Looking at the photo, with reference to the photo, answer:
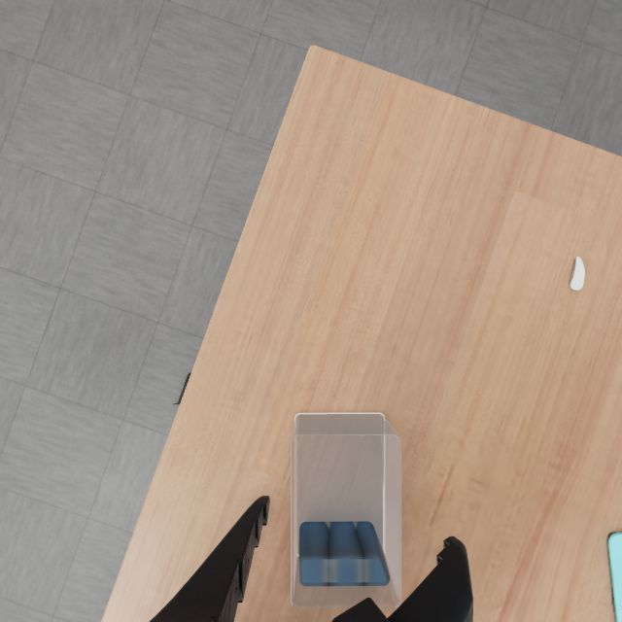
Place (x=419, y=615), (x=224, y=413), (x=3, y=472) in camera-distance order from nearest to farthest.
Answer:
(x=419, y=615) → (x=224, y=413) → (x=3, y=472)

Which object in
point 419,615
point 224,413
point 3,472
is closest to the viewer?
point 419,615

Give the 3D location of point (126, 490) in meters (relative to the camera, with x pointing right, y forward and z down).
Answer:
(-0.687, 0.890, 0.669)

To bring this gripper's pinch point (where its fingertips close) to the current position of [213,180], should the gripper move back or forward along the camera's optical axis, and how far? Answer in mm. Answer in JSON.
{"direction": "forward", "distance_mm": 765}

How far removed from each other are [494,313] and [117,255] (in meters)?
1.14

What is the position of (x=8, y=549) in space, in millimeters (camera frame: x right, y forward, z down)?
(-1125, 887, 887)

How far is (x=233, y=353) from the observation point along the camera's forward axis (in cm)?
14.7

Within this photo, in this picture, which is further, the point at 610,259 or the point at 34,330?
the point at 34,330

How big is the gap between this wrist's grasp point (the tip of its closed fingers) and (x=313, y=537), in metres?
0.02

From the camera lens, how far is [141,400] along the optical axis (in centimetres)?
89.2

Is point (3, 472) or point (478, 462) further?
point (3, 472)

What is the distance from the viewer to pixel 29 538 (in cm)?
88.7

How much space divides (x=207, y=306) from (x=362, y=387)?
2.823ft

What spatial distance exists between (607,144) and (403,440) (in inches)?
58.80

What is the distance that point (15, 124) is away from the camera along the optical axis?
895 millimetres

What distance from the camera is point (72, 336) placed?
0.89 m

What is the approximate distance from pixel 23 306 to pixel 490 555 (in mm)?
1408

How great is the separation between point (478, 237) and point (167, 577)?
283 mm

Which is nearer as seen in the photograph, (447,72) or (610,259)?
(610,259)

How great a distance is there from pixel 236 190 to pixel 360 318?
0.93 metres

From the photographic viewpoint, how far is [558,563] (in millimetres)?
147

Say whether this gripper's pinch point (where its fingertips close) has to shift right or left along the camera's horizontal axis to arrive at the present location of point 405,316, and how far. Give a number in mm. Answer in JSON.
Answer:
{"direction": "right", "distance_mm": 65}

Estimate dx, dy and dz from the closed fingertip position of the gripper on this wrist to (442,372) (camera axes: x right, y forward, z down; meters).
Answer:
(0.088, 0.015, -0.065)

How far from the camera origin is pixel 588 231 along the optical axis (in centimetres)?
14.8

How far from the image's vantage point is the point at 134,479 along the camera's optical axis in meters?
0.89

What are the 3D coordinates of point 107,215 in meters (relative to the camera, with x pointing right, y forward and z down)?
(-0.764, 0.895, -0.359)

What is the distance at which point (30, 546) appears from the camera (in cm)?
88.7
